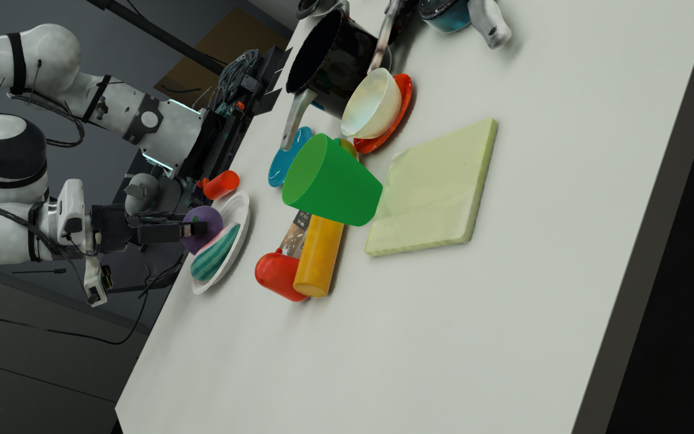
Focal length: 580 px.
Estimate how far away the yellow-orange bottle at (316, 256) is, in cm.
58.0
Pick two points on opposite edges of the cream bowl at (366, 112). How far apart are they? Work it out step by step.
Actual size ≈ 7.3 cm
Edge pixels: (356, 138), (391, 75)
Size in the image = sqrt((391 - 356)^2 + (138 - 75)^2) = 72 px
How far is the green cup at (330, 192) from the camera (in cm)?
55.5
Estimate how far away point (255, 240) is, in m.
0.826
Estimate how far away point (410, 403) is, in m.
0.409
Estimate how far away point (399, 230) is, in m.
0.505
